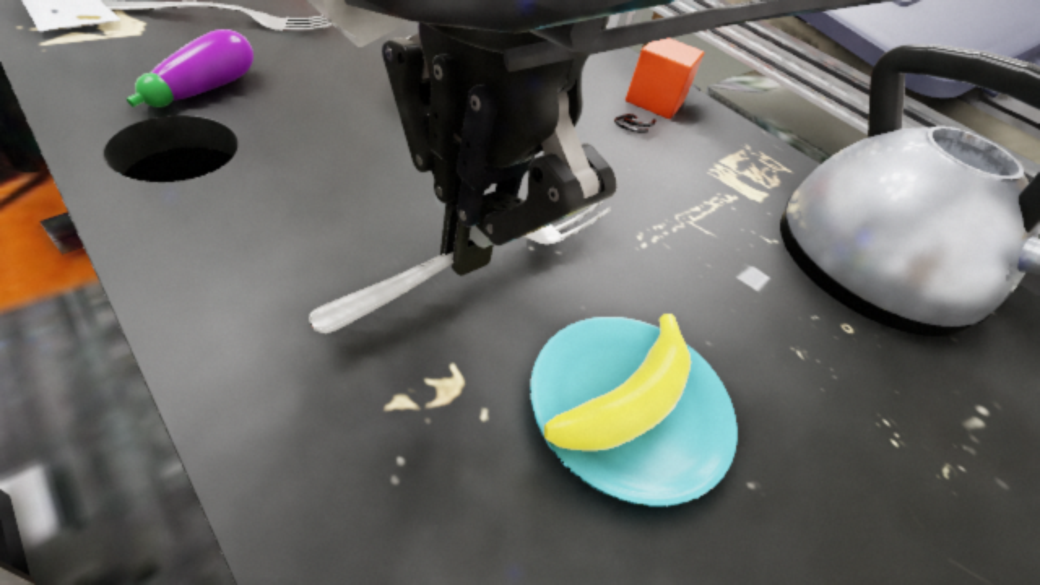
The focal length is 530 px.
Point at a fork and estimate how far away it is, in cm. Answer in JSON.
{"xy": [338, 309], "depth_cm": 24.4}
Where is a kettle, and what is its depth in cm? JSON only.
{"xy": [914, 200], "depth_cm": 29.5}
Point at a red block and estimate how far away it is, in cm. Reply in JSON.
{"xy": [673, 75], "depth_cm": 43.4}
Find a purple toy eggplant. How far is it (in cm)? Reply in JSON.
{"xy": [174, 82], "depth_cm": 34.4}
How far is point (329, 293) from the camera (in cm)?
27.1
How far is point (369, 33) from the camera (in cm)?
8.5
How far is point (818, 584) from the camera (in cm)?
21.4
